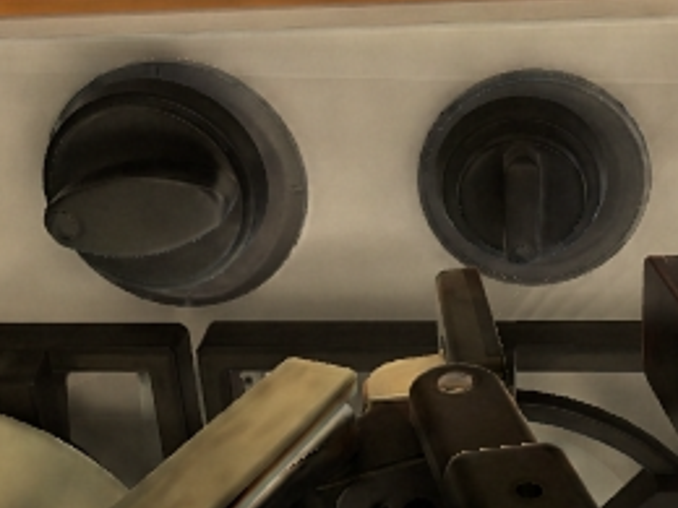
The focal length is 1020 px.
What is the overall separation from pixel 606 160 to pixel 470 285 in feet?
0.231

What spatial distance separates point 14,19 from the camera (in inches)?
9.13

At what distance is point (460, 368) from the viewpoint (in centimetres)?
12.7

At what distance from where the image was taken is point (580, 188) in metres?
0.204

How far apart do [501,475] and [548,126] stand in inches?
4.67

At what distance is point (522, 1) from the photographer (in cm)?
21.3

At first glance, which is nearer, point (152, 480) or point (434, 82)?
point (152, 480)

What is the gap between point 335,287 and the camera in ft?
0.778

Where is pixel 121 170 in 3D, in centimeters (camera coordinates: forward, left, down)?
(21.1, 4.5, -1.7)

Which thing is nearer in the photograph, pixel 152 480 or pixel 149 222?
pixel 152 480

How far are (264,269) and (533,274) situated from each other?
6.1 cm

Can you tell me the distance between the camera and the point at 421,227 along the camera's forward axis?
22.7 cm

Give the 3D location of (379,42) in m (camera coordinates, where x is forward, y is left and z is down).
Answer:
(0.210, -0.008, -0.044)

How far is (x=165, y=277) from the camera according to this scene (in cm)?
22.8

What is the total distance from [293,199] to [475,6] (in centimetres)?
5.8

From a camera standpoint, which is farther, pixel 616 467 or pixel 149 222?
pixel 616 467

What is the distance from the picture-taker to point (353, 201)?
0.744ft
